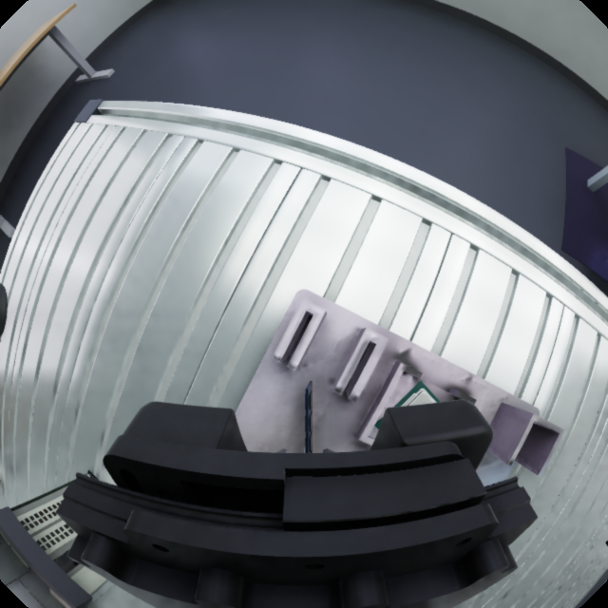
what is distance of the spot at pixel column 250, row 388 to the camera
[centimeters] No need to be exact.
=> 18
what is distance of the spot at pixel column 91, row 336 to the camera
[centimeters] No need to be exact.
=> 20
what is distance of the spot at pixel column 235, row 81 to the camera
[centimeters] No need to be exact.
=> 111
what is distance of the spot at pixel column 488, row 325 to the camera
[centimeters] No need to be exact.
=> 17
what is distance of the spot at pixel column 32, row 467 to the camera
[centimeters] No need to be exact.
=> 19
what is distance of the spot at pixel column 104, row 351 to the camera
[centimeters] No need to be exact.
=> 19
